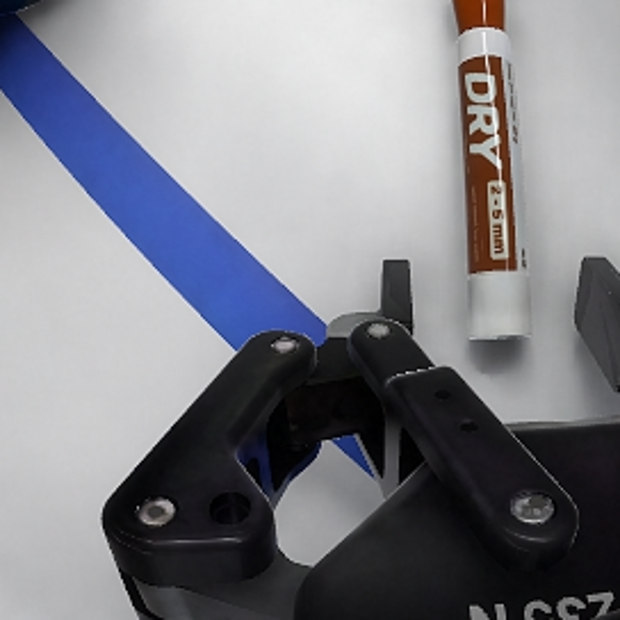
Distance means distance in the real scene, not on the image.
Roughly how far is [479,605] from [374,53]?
16.8 centimetres

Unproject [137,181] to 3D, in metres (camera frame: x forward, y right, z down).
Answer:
(0.188, -0.056, -0.040)

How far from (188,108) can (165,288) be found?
60mm

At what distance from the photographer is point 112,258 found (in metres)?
0.186

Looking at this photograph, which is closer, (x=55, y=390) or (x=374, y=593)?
(x=374, y=593)

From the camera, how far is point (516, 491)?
7.3 centimetres

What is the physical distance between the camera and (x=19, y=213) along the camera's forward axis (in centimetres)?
19.2

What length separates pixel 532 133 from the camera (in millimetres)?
175

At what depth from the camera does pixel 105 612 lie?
175 millimetres

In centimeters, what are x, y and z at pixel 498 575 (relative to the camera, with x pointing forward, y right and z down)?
(6.9, 2.2, 3.4)

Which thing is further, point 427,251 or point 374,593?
point 427,251

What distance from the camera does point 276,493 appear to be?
0.113 metres

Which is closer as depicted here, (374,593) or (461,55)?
(374,593)

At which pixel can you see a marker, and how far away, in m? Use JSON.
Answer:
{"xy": [488, 254], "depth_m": 0.156}

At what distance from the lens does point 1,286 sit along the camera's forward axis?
190 millimetres

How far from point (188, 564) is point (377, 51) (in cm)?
16.4

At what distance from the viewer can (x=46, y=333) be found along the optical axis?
0.611 ft
